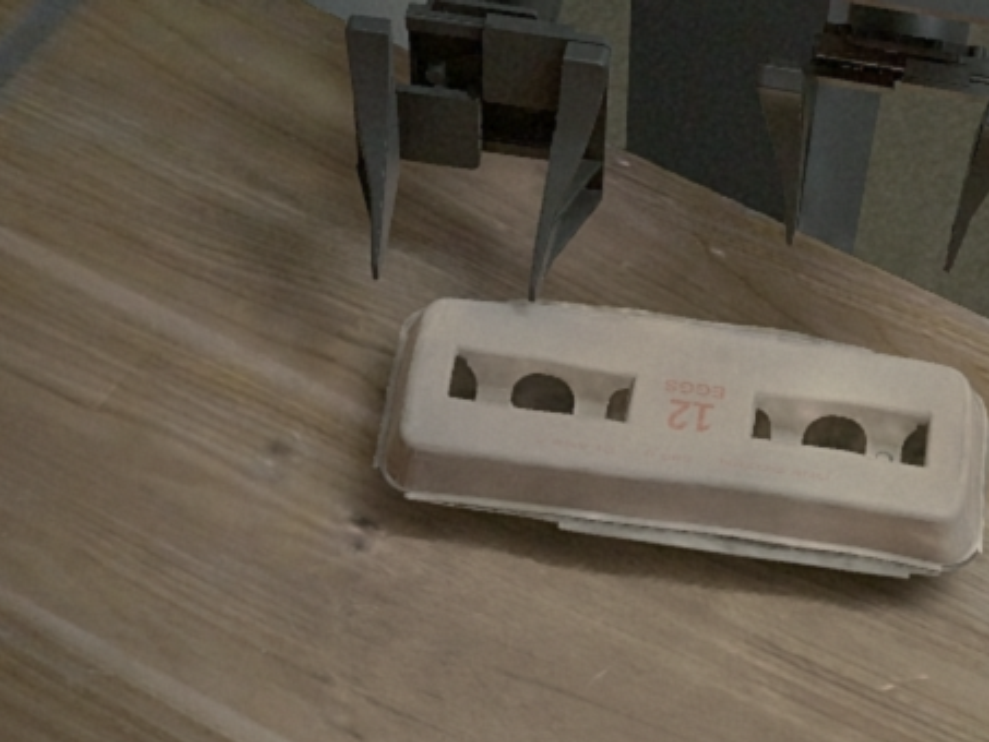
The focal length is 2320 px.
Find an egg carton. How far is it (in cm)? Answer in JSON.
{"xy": [647, 435], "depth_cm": 110.7}
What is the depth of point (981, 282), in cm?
233.6
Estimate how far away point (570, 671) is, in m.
1.118
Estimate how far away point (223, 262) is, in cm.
122.7
